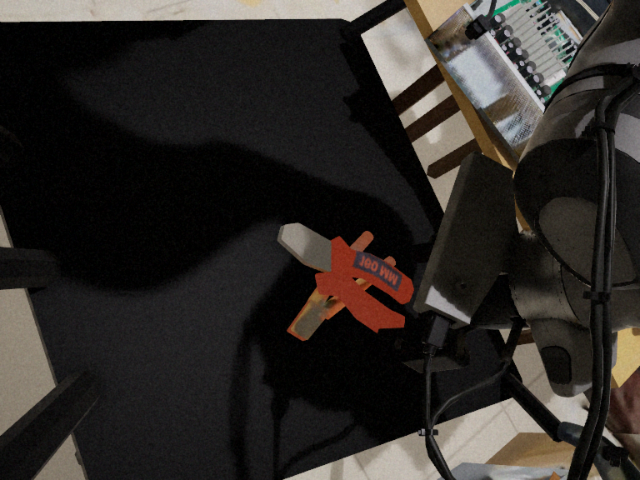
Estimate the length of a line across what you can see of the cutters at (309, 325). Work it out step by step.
Physical size: about 4.7 cm
Endpoints: (300, 339), (327, 300)
Size in the image = sqrt((327 - 300)^2 + (339 - 300)^2) = 47 px
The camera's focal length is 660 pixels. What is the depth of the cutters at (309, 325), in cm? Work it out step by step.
Distance from the camera = focal length * physical size / size in the image = 660 * 4.7 / 47 = 66.0 cm
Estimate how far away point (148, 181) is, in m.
0.602
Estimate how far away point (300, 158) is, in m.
0.679
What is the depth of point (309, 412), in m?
0.614
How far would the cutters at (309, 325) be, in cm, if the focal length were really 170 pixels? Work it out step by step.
Distance from the camera = focal length * physical size / size in the image = 170 * 4.7 / 47 = 17.0 cm
